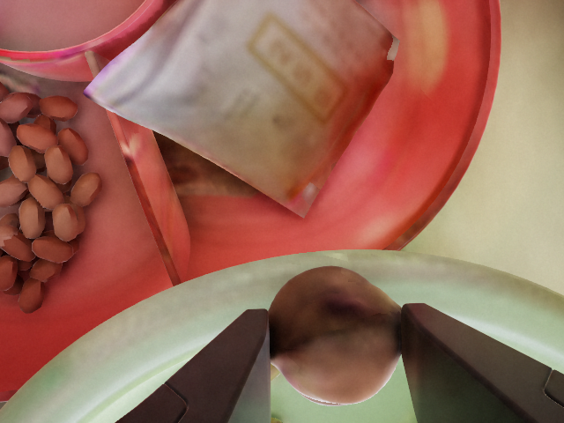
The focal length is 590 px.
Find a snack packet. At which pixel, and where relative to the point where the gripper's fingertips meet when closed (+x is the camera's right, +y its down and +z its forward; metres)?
[281, 69], offset (-0.009, -0.066, 0.065)

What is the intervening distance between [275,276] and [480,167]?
0.111m

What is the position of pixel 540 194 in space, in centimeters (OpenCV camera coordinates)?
(9.7, -0.6, 22.0)

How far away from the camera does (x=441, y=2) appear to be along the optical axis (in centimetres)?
18.3

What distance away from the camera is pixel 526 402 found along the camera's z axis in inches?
2.67

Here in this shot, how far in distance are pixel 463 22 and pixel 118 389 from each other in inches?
5.50

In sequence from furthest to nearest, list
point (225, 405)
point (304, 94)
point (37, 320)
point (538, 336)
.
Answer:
point (37, 320) → point (304, 94) → point (538, 336) → point (225, 405)

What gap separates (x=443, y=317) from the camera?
9.9 centimetres

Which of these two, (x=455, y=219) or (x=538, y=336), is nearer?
(x=538, y=336)

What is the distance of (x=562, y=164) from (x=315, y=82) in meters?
0.103

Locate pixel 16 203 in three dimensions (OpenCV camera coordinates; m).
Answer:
(-0.092, -0.003, 0.202)

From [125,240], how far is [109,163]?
1.09 inches

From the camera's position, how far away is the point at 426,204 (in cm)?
16.5

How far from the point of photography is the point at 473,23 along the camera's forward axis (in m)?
0.167

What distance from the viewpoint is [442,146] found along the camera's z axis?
0.576ft

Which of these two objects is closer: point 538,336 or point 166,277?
point 538,336

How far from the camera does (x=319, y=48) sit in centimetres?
18.0

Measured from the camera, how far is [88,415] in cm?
14.7
